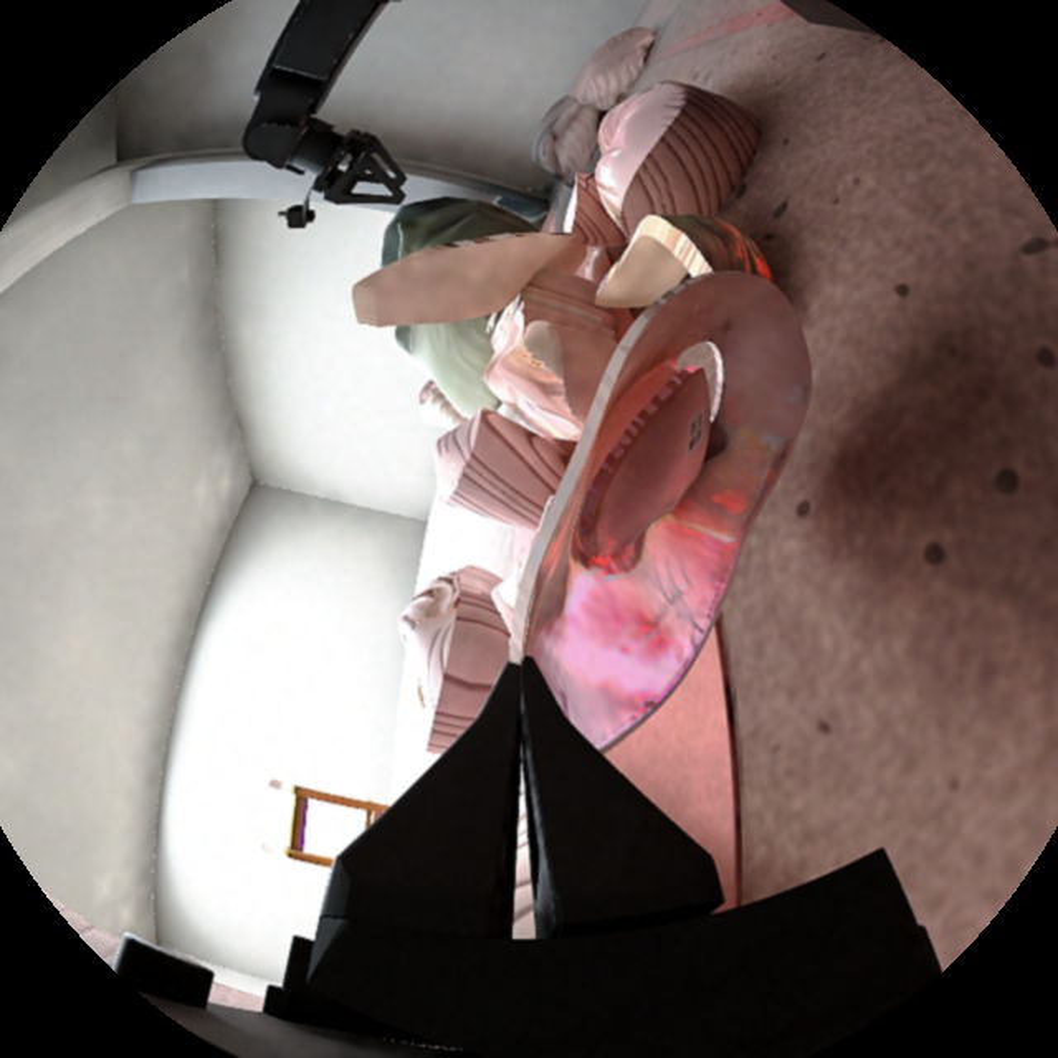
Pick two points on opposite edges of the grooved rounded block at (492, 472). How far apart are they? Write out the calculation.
Physical size ≈ 16.0 cm
Endpoints: (472, 514), (518, 423)
Size in pixels = √((518 - 472)² + (514 - 423)²) = 102 px
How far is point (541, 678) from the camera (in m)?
0.090
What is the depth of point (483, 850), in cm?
3.8
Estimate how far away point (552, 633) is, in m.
0.155
